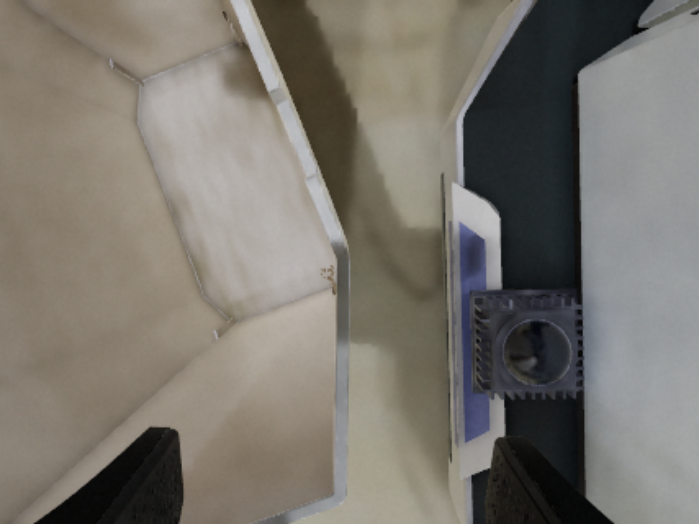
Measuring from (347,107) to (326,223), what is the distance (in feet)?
1.59

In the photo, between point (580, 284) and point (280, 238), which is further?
point (280, 238)

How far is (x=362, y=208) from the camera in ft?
2.03

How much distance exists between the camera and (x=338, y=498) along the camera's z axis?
0.15 m

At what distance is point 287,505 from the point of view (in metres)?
0.16

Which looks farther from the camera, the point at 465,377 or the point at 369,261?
the point at 369,261

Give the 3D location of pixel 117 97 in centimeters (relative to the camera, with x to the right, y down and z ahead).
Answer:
(-20.9, -14.8, 56.2)

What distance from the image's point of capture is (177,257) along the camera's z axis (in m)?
0.58

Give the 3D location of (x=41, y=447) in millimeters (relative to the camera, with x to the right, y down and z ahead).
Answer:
(-137, 82, 276)

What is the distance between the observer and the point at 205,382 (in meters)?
0.37

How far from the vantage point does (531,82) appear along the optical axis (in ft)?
1.44

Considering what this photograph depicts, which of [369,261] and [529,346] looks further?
[369,261]

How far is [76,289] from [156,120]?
274mm

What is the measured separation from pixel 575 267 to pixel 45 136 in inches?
14.53

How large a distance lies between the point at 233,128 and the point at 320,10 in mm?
143

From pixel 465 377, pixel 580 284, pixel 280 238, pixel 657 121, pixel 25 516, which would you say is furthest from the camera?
pixel 280 238

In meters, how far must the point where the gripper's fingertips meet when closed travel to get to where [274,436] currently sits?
0.09

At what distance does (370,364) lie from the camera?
0.62m

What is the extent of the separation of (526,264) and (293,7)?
34.9 centimetres

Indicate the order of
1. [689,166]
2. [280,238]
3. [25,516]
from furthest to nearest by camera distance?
[280,238]
[689,166]
[25,516]

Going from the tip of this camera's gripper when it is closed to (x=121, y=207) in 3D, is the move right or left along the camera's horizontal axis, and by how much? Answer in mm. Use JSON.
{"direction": "left", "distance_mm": 179}

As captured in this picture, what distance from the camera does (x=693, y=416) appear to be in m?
0.30

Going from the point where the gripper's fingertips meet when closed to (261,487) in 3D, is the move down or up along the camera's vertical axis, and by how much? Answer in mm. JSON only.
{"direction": "down", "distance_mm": 19}

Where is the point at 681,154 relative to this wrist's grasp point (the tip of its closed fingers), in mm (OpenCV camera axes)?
(161, -95, 167)

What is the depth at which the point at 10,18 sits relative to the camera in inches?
15.84

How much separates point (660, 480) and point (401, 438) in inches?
12.65

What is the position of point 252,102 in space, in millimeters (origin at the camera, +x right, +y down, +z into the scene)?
(-93, -154, 606)
